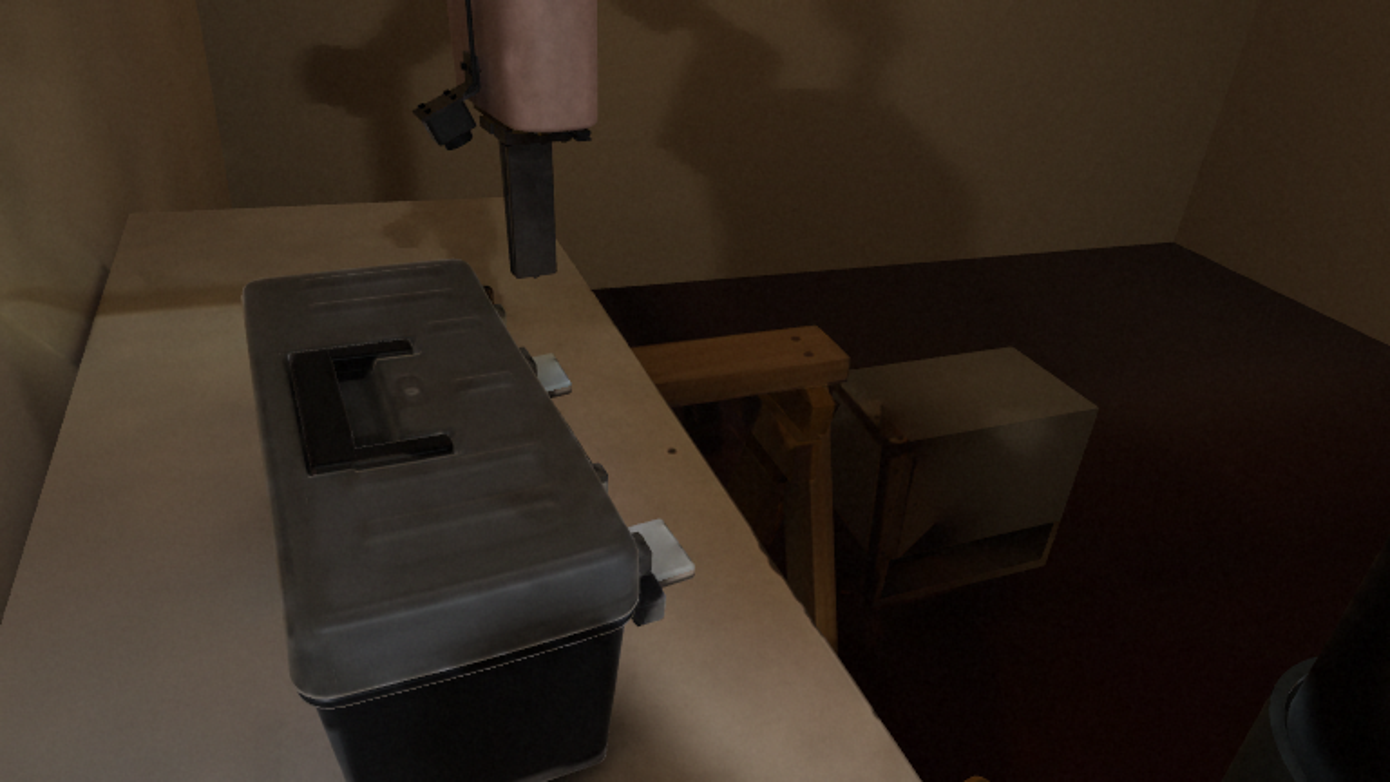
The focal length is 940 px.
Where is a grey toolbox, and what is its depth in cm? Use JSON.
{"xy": [377, 419], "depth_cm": 45.3}
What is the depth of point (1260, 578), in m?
1.870
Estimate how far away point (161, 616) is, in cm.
50.0
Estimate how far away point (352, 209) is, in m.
1.038
